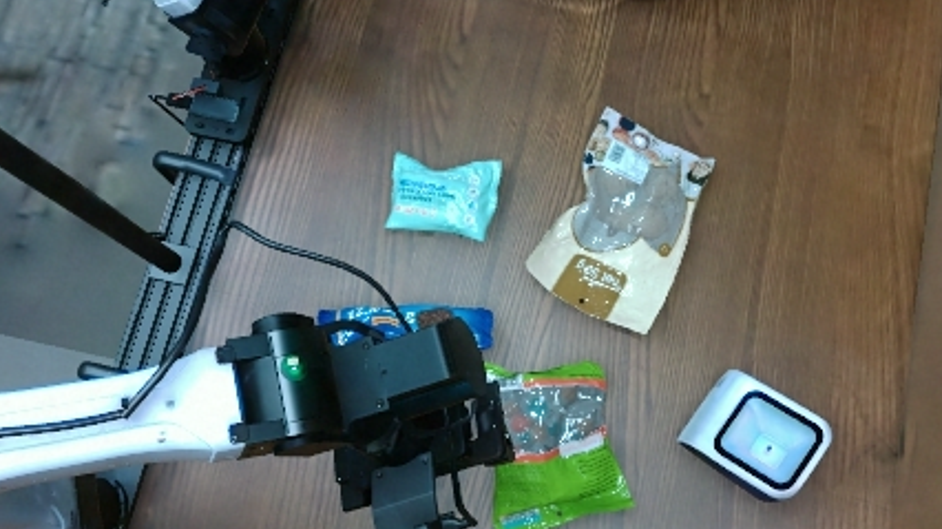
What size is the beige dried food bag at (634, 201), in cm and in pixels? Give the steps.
Real size ~ 21.1 cm
Endpoints: (581, 309), (665, 142)
Size in the image = sqrt((665 - 581)**2 + (309 - 142)**2) = 187 px
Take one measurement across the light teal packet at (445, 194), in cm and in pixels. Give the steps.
Real size ~ 11.3 cm
Endpoints: (393, 187), (497, 202)
Size in the image = sqrt((497 - 393)**2 + (202 - 187)**2) = 105 px
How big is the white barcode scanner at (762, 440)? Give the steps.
Real size ~ 12.2 cm
Endpoints: (703, 401), (811, 473)
Size in the image = sqrt((811 - 703)**2 + (473 - 401)**2) = 130 px
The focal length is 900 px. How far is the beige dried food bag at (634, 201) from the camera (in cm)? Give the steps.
Depth = focal length * real size / size in the image = 900 * 21.1 / 187 = 101.6 cm
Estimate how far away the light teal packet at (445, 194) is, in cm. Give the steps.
Depth = focal length * real size / size in the image = 900 * 11.3 / 105 = 96.9 cm
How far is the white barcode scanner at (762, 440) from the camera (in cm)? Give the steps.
Depth = focal length * real size / size in the image = 900 * 12.2 / 130 = 84.5 cm
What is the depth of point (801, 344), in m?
0.943
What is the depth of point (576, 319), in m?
0.953
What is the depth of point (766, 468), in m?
0.861
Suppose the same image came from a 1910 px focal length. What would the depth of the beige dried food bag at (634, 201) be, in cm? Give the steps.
Depth = focal length * real size / size in the image = 1910 * 21.1 / 187 = 215.5 cm
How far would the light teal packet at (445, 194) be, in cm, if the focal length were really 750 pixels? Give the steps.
Depth = focal length * real size / size in the image = 750 * 11.3 / 105 = 80.7 cm
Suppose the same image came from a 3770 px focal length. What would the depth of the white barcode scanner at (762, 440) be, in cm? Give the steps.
Depth = focal length * real size / size in the image = 3770 * 12.2 / 130 = 353.8 cm
